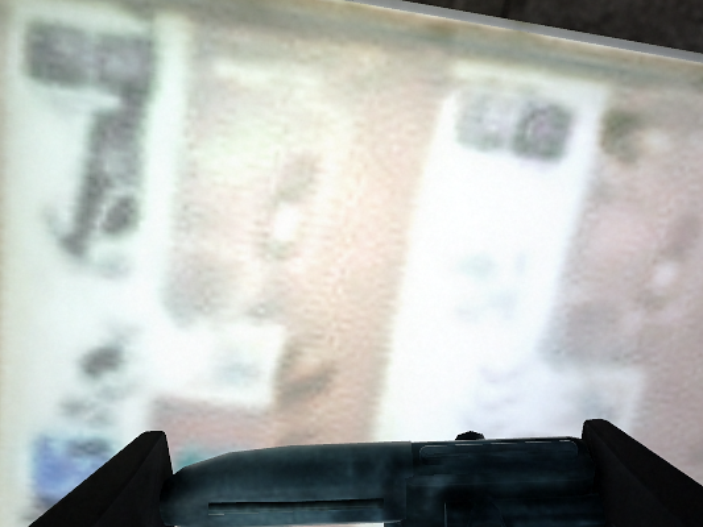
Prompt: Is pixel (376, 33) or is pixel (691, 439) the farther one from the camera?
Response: Pixel (691, 439) is farther.

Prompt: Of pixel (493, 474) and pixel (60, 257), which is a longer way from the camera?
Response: Probably pixel (60, 257).

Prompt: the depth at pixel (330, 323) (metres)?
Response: Depth: 0.201 meters.

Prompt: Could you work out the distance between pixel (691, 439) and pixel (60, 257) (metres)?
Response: Around 0.172 meters.

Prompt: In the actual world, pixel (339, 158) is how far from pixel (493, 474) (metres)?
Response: Looks like 0.101 meters.

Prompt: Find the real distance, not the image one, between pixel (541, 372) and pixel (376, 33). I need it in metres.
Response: Around 0.096 meters, point to point.

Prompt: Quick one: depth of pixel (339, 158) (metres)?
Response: The depth is 0.188 meters.

